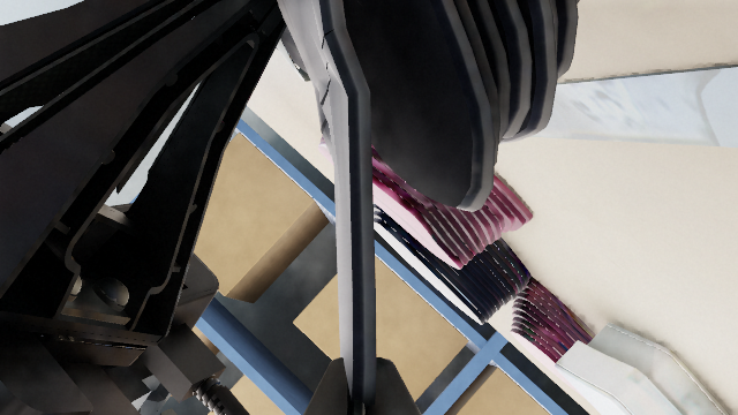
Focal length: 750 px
Can you tell how far point (396, 25) is from the camera (millimeters)? Just the number. 110
Estimate, in the real 3D scene, the distance from point (600, 334) to point (486, 311). (Unit: millimeters) Just the number. 74
What's the camera depth reading for point (413, 247) (millimeters)? Just the number. 472
Depth of point (486, 311) from the viewer (millimeters)? Just the number. 488
I want to know how far point (646, 367) is from the camera. (Unit: millimeters) Just the number. 399
I'm trying to tell which is farther from the camera, point (127, 408) or point (600, 334). point (600, 334)
What distance is point (91, 78) from the camera at (millimeters)? Just the number. 131
